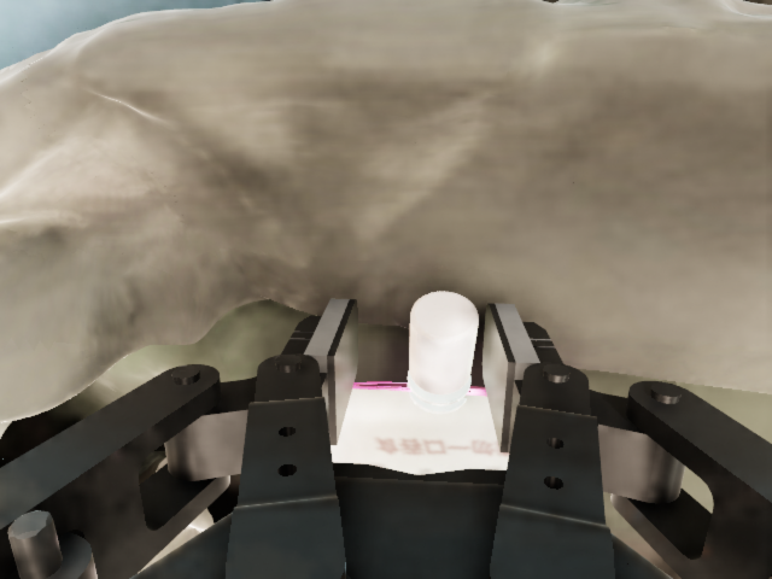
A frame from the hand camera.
Q1. How much up-down offset separates the point at (655, 354) from the TCP's approach line in the tool frame?
A1. Roughly 0.3 in down.

Q2. Do we move right or left to line up with the point at (579, 327)?
A2. I'd say right.

Q3. How should I move, left or right, to get my gripper in line with the point at (632, 380)?
A3. My answer: right.

Q4. How much left-right adjustment before the fingers are lined up with the point at (655, 354)?
A4. Approximately 2.6 in to the right.

Q5. Given the gripper's current pointing direction, how far ahead of the fingertips is the point at (632, 380)?
A5. Still 1.0 in.

Q6. Looking at this wrist-camera photo, should the end effector go up or down to be pointed right at the point at (632, 380)?
A6. It's down.

Q7. tcp to the point at (579, 327) along the approach axis, how far
A7. Around 0.4 in forward.

